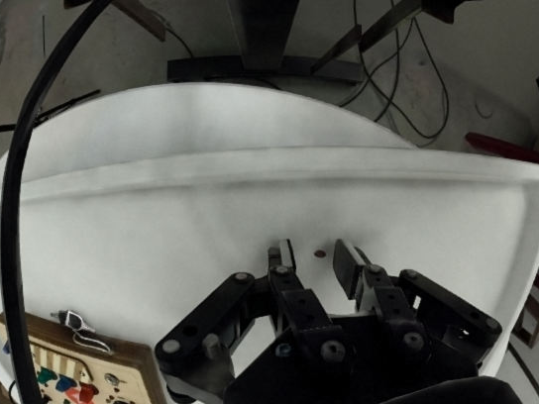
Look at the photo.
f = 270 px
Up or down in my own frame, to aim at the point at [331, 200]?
up
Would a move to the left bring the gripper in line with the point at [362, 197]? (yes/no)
No.
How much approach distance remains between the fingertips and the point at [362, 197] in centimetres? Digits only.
0.7
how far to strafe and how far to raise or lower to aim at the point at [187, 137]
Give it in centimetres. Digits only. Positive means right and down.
-7.6, -7.2
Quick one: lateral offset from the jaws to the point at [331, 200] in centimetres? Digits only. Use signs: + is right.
1.2
